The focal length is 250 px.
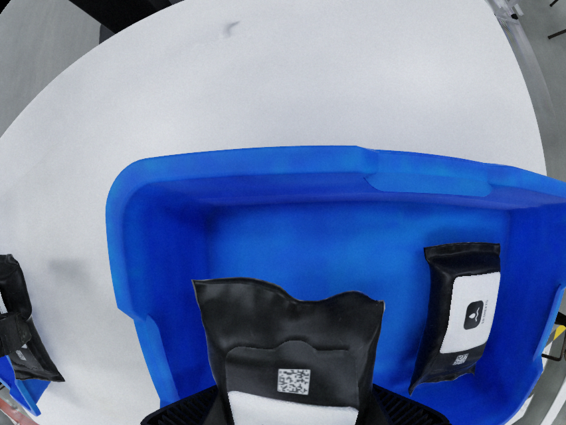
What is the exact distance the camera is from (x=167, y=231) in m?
0.130

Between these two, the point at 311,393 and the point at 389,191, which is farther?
the point at 389,191

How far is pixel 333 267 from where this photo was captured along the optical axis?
173 millimetres

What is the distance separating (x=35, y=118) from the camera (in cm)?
17.3

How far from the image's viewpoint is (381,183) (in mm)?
102

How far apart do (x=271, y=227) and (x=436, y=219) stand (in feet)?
0.415

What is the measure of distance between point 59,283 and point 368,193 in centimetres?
31.7

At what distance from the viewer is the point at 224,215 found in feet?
0.564

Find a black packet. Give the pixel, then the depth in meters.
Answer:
(303,412), 0.078 meters

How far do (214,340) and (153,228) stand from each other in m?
0.067

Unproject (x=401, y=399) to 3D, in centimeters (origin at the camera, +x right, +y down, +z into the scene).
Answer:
(5.2, 8.2, 7.8)

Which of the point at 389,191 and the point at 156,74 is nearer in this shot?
the point at 389,191

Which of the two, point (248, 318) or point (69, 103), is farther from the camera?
point (69, 103)

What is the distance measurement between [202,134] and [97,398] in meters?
0.375

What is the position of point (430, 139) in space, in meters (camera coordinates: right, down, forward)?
(0.113, -0.058, 0.163)

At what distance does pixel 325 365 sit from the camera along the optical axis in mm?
82

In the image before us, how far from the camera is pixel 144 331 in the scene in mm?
112

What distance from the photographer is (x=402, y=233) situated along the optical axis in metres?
0.168
